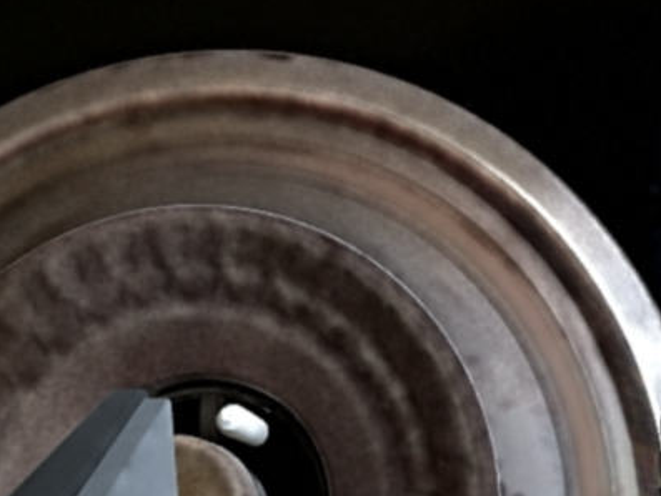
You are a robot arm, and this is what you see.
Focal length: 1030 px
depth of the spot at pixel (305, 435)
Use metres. I'd say 0.214 m.
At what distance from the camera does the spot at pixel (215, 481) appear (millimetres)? 187 mm or so.
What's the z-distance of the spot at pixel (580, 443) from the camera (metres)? The spot at pixel (580, 443) sits about 0.216 m away.
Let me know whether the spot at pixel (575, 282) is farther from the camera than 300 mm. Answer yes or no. no
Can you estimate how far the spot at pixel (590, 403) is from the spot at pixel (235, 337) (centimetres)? I get 7.7 cm.
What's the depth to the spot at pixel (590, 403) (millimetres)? Its depth is about 216 mm.
